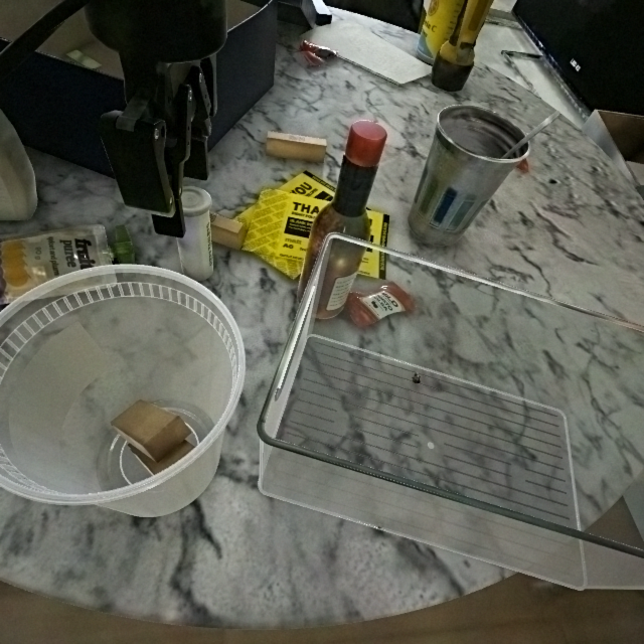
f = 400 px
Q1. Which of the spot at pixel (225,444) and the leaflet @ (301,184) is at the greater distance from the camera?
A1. leaflet @ (301,184)

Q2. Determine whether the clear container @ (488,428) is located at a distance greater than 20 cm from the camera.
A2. yes

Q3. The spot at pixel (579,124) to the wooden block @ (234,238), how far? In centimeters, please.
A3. 107.7

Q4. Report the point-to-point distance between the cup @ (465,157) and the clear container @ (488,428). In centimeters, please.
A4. 24.4

